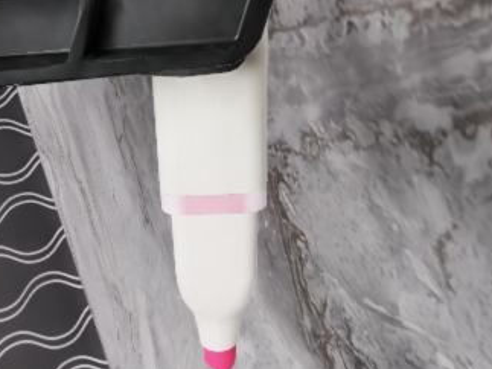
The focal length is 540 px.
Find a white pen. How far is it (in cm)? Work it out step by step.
Position in the image: (191, 157)
Endpoints: (161, 200), (266, 200)
Size in the image = 266 − 161 = 105 px
True size ≈ 1.1 cm
Distance from the camera = focal length × true size ÷ size in the image = 540 × 1.1 ÷ 105 = 5.7 cm
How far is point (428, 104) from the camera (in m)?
0.137
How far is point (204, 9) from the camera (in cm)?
4.7
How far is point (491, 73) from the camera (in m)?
0.122
